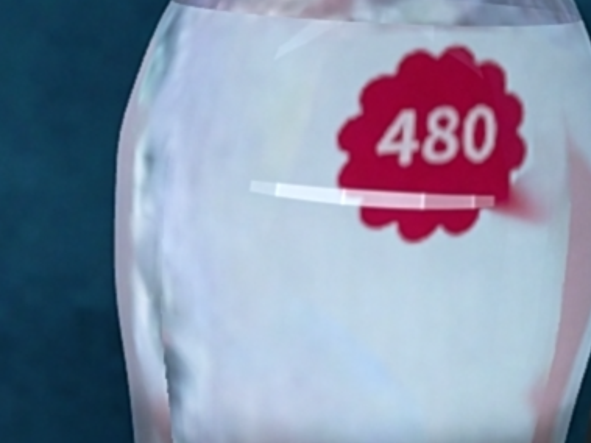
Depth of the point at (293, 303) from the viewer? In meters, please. 0.122 meters
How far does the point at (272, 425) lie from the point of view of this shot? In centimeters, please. 12.7 centimeters
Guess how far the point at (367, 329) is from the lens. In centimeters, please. 12.1 centimeters
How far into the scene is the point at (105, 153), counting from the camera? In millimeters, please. 185 millimeters
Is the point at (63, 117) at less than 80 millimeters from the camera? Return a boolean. false
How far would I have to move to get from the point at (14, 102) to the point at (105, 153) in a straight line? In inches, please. 0.7 inches
